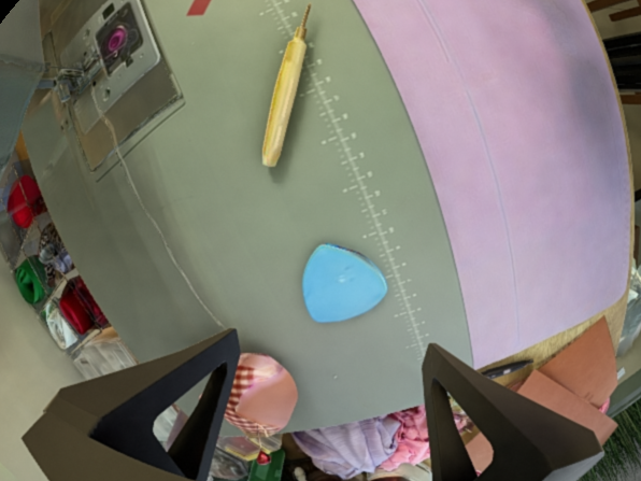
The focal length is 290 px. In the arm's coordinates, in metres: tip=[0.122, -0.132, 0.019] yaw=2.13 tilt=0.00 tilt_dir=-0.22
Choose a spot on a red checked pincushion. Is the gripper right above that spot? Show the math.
Red checked pincushion: pixel (261, 387)
Going straight down, the gripper lands at: (336, 293)
Gap right in the picture: about -0.041 m
Gap up in the picture: about -0.060 m
Picture right, in the arm's axes = (cos(yaw), sin(yaw)) = (cos(2.13), sin(2.13)) = (-0.531, 0.848)
Picture up, in the arm's axes = (-sin(yaw), cos(yaw)) = (-0.848, -0.531)
Move = gap right * picture right + gap up * picture up = -0.041 * (-0.531, 0.848) + (-0.060) * (-0.848, -0.531) = (0.073, -0.003) m
Target = tip + move = (0.122, -0.132) + (0.073, -0.003) = (0.195, -0.135) m
Distance to move = sqrt(0.073^2 + (-0.003)^2) = 0.073 m
Lined up (within 0.02 m)? 0.073 >= 0.02, so no
